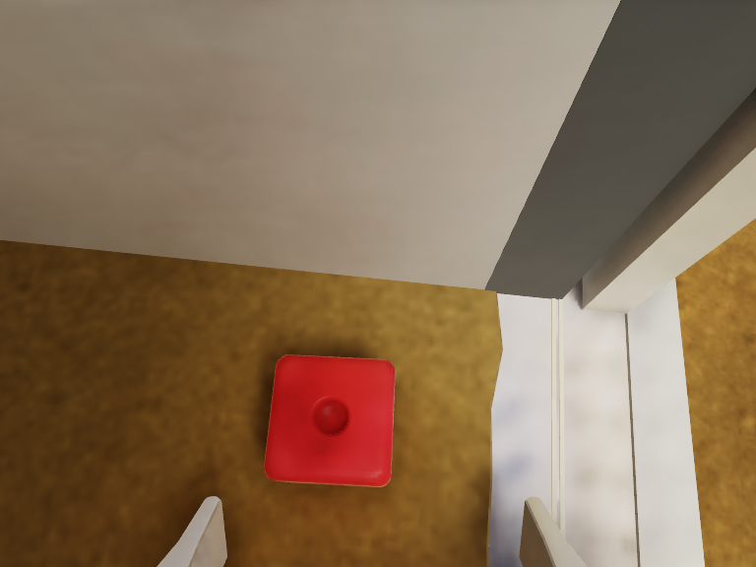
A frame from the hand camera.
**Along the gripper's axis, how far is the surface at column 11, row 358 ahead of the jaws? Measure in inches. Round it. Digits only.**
2

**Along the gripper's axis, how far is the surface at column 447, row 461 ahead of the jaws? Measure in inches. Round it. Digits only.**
1

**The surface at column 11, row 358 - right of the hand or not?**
no

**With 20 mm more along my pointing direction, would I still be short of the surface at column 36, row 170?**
yes

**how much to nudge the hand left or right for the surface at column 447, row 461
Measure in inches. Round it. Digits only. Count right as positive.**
1

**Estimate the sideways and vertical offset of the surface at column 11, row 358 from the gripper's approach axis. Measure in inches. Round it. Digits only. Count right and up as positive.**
(-5, 1)

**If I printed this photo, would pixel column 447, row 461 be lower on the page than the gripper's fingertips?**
no

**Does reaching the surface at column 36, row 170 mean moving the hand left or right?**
left

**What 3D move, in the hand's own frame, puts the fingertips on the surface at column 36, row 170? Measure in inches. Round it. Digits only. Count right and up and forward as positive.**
(-4, 4, 1)

